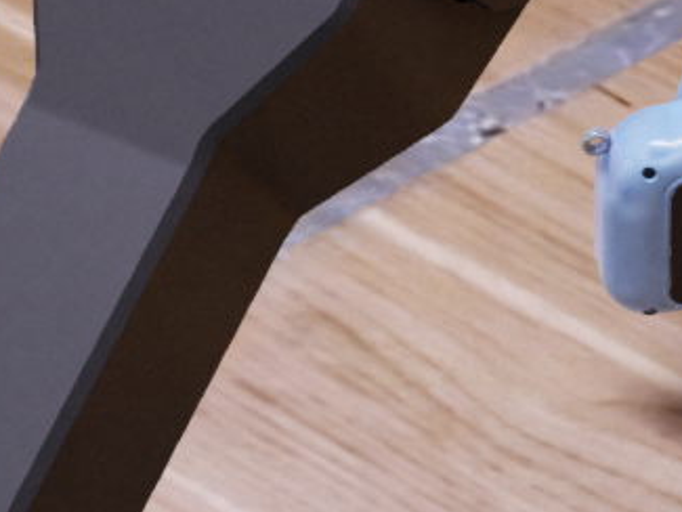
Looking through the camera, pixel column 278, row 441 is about 47.6 inches away.
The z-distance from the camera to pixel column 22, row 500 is 33.0 inches.
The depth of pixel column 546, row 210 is 50.8 inches.
